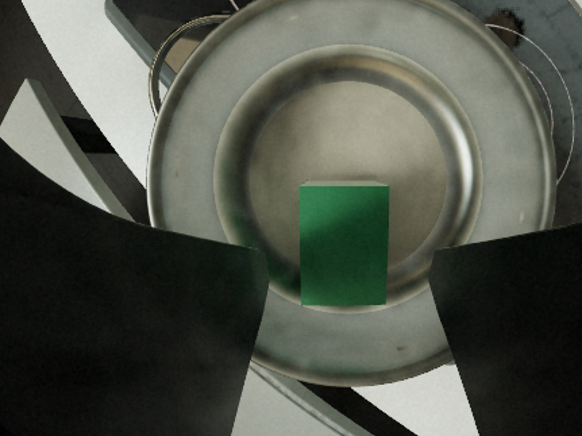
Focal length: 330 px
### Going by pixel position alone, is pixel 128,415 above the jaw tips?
no

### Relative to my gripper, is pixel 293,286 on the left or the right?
left

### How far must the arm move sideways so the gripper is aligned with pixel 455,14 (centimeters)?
right 3 centimetres

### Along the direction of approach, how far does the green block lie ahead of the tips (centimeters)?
1 centimetre

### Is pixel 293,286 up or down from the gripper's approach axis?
down

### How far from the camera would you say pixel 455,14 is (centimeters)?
8 centimetres

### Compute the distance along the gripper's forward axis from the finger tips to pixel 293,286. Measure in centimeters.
3 centimetres

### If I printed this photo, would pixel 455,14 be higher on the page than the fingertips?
yes

